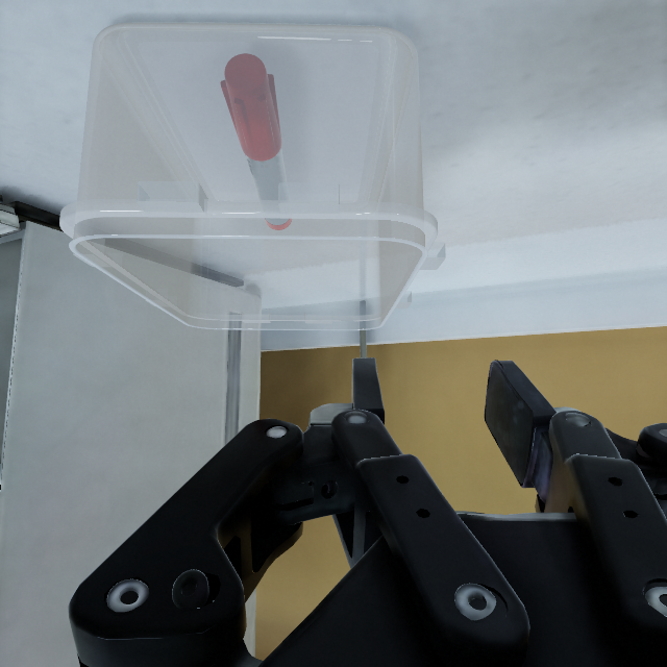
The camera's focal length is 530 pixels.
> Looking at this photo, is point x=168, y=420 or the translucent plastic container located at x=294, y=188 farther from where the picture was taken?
point x=168, y=420
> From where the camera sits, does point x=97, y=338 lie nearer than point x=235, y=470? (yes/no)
no
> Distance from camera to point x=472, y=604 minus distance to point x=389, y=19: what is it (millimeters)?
-108 millimetres
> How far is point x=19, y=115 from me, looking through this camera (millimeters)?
235 millimetres
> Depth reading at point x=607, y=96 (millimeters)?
219 millimetres
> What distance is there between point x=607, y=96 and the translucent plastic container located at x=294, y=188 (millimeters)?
155 millimetres
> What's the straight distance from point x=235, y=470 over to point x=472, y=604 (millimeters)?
51 millimetres
